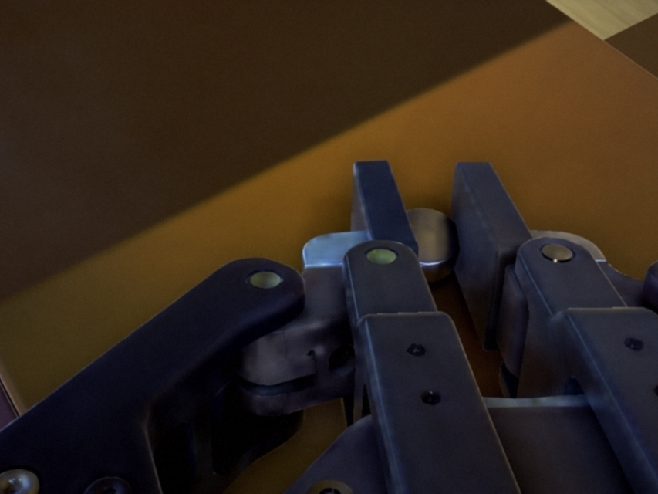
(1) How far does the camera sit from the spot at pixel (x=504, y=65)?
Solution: 0.214 m.
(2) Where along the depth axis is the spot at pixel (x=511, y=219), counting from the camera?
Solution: 0.144 m.
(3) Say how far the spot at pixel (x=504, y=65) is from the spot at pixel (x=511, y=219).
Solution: 0.083 m.
